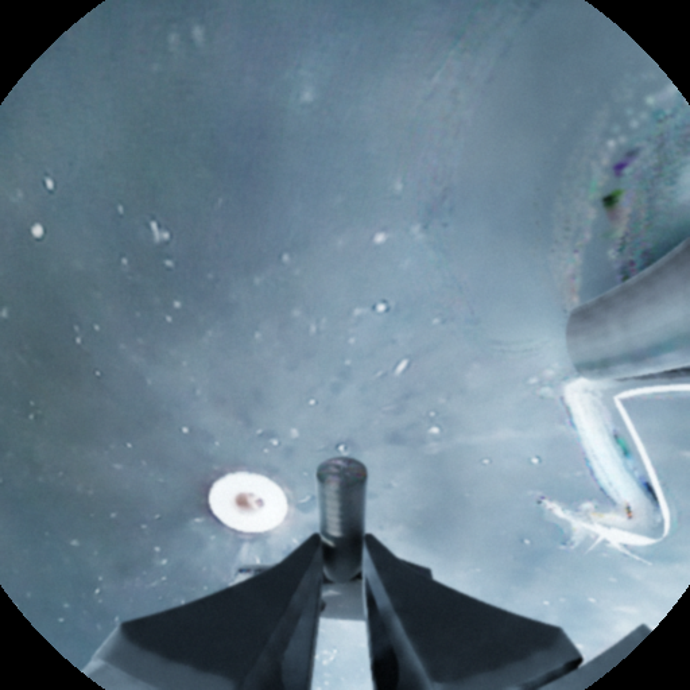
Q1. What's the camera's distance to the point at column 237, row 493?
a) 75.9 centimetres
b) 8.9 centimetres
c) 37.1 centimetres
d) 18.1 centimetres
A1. d

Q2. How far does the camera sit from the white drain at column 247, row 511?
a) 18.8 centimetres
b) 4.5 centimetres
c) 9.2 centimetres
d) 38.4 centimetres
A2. a

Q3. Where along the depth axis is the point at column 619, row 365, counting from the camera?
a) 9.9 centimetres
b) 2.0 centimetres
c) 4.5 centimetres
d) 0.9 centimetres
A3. c

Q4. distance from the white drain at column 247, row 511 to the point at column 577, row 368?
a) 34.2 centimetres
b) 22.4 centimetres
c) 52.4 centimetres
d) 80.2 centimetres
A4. b

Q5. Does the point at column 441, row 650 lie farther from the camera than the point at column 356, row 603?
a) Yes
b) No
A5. b

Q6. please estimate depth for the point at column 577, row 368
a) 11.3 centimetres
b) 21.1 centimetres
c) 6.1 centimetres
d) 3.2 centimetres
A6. c

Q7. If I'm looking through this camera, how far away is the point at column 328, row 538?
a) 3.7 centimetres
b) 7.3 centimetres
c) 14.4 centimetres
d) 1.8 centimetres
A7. b

